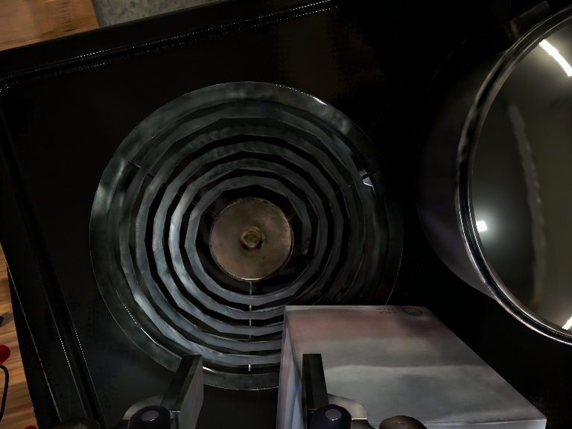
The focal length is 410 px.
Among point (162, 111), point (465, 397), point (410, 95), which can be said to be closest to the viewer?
point (465, 397)

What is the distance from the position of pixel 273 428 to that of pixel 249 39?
30.1 centimetres

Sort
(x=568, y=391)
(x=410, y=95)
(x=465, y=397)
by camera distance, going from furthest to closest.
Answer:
(x=568, y=391) > (x=410, y=95) > (x=465, y=397)

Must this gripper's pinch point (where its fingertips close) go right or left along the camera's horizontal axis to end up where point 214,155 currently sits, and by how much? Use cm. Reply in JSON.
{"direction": "left", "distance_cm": 3.7}

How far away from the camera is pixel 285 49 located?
30.3 cm

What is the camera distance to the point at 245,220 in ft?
0.99

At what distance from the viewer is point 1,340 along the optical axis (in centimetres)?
118.6

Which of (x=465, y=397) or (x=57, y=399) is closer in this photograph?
(x=465, y=397)

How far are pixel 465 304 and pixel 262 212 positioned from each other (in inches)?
7.15

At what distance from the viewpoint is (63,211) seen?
0.988 ft

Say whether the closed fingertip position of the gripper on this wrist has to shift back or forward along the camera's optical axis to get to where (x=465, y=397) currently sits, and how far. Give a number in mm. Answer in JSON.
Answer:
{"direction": "forward", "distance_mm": 35}

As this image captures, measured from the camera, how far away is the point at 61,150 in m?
0.30

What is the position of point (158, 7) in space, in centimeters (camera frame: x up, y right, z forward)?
(17.0, -10.4, 33.9)

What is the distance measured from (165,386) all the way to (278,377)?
88 millimetres

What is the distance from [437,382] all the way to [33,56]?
32.3 cm

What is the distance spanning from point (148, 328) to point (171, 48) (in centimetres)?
20.7

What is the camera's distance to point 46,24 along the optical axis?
111.5 centimetres

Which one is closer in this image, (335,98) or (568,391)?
(335,98)

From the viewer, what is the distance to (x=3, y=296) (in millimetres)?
1174

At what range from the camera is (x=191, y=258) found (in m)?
0.30

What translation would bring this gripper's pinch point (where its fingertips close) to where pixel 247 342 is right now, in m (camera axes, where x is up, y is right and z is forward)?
(-0.030, -0.016, 0.139)

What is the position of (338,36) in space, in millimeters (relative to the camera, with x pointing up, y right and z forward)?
(131, 39, 305)

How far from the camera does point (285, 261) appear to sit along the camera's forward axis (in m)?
0.31

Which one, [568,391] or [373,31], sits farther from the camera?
[568,391]

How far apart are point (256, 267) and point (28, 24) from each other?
3.878 feet

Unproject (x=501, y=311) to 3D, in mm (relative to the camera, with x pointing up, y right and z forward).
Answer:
(-79, 176, 338)

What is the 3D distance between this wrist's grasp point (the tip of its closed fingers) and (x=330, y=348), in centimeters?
8.7
